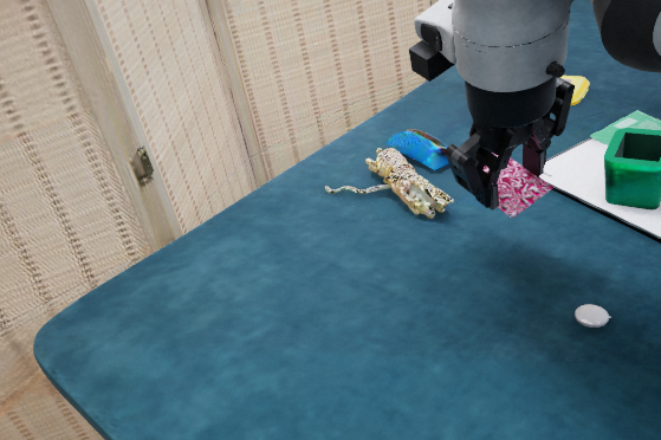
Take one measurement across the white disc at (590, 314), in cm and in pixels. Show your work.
Actual size ≈ 2.7 cm
Endpoints: (581, 305), (602, 326)
Size in the image = √((602 - 581)² + (326 - 305)²) = 30 px
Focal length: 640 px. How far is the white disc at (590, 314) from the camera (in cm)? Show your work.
Depth = focal length × actual size / size in the image = 640 × 2.7 / 30 = 57.6 cm
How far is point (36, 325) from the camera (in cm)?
91.9
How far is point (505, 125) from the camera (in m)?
0.551
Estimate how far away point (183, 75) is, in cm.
105.5
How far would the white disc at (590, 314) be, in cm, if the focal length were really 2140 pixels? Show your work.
Depth = focal length × actual size / size in the image = 2140 × 2.7 / 30 = 192.6 cm
